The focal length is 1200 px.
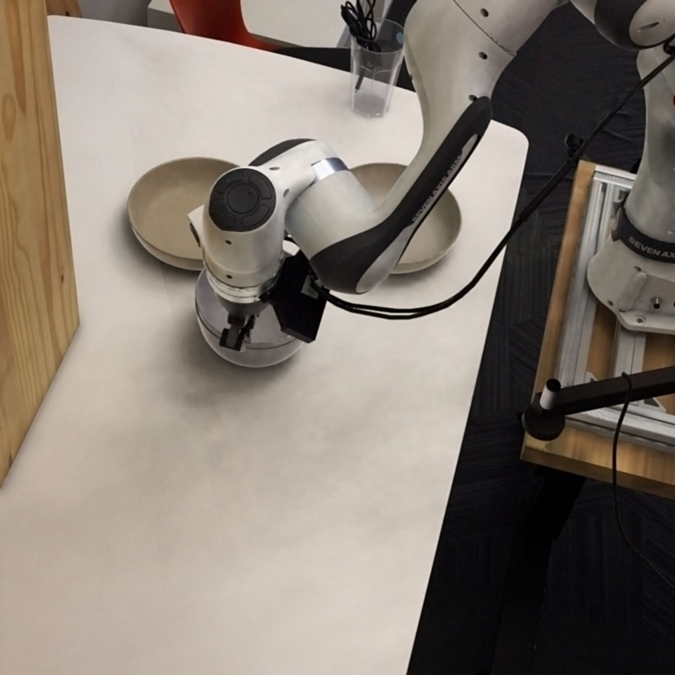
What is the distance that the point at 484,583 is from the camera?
7.573 feet

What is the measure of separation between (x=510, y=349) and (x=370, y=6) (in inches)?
39.67

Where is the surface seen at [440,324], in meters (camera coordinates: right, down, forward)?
(0.151, -0.019, 1.760)

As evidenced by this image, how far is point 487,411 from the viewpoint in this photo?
8.432 ft

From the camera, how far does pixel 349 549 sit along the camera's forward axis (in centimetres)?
150.9

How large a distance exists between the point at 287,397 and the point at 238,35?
1175 mm

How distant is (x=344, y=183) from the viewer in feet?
4.169

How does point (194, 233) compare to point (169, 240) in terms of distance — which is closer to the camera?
point (194, 233)

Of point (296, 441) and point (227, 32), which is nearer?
point (296, 441)

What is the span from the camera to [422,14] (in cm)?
118.7

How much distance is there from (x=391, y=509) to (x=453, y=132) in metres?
0.557

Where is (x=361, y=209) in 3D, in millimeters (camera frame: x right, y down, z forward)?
(25, -135, 1258)

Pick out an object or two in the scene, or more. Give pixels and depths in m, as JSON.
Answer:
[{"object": "grey bowl", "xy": [258, 356], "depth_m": 1.617}, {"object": "black cable", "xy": [360, 31], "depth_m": 1.939}]

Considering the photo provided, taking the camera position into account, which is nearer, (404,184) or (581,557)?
(404,184)

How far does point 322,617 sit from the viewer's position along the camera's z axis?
56.95 inches

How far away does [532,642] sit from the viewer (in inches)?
81.93

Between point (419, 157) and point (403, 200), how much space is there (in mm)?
47

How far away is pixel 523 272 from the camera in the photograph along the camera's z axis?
9.322 ft
